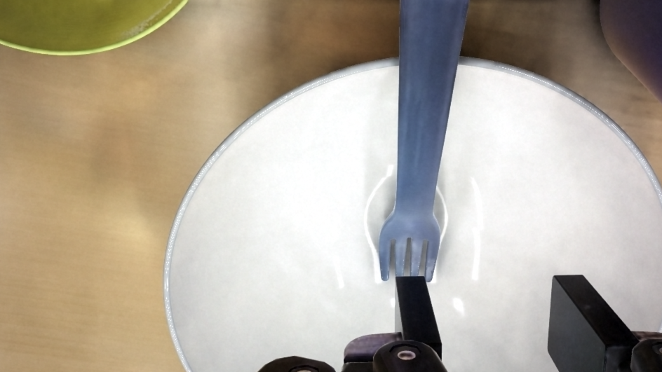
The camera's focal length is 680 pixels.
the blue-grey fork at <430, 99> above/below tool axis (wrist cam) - 46 millimetres up
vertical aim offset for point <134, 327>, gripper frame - 78 millimetres down
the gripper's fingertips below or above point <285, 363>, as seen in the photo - above
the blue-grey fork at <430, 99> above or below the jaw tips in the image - above
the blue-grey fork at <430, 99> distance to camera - 202 millimetres
